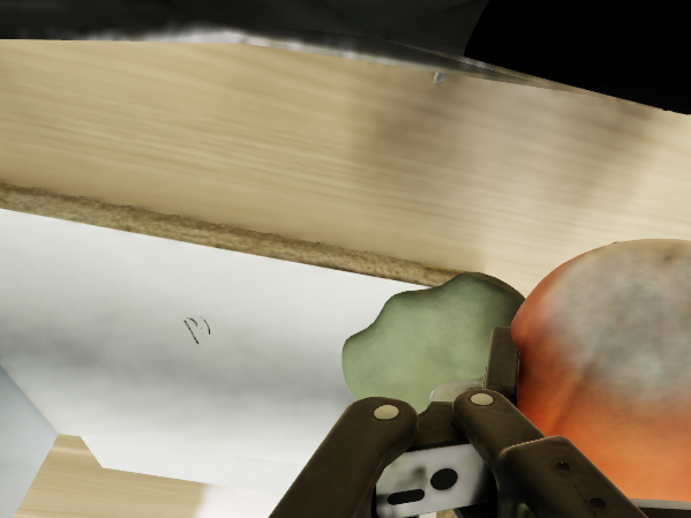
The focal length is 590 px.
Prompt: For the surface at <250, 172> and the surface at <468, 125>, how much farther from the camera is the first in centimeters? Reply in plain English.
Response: Taking the surface at <468, 125> as the reference, the surface at <250, 172> is farther away by 5.3 cm.

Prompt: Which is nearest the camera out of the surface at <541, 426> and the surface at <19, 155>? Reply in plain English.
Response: The nearer to the camera, of the surface at <541, 426> and the surface at <19, 155>, is the surface at <541, 426>.

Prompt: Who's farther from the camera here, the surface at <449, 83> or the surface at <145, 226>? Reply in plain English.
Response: Comparing the surface at <145, 226> and the surface at <449, 83>, the more distant object is the surface at <145, 226>.

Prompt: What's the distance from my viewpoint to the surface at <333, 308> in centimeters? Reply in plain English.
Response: The camera sees the surface at <333, 308> at a depth of 34.3 cm.

